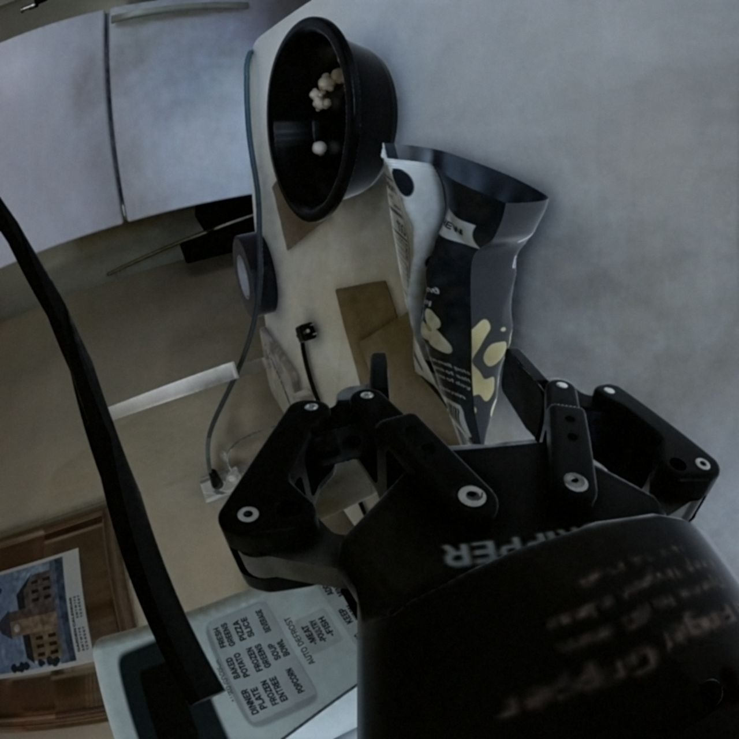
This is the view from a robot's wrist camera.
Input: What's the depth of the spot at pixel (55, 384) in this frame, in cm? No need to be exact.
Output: 98 cm.
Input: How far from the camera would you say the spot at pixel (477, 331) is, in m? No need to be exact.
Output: 0.18 m.
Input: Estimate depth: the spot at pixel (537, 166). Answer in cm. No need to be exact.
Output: 16 cm.
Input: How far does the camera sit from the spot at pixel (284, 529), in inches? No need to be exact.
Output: 3 in.
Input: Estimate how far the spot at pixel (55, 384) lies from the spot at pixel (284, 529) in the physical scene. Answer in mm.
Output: 1424 mm.
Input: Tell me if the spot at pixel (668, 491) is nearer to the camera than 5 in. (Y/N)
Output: Y.
